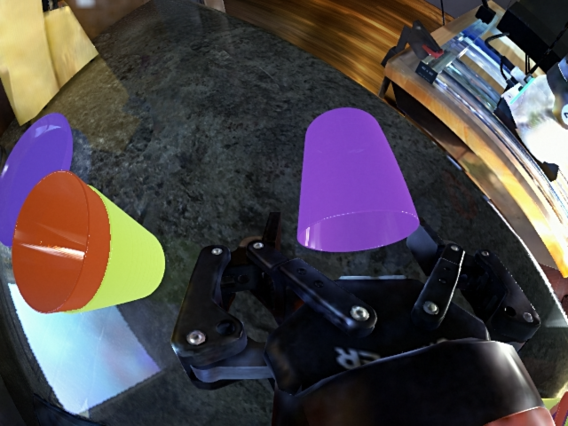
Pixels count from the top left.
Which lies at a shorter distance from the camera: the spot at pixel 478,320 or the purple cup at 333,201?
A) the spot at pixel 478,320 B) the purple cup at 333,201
A
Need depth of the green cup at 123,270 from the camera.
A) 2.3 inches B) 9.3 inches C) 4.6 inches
C
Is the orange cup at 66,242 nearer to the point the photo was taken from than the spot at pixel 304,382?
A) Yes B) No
B
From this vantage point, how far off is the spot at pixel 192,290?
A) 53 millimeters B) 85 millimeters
B
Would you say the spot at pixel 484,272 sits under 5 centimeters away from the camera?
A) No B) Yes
A
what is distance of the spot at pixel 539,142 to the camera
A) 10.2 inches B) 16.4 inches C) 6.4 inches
A
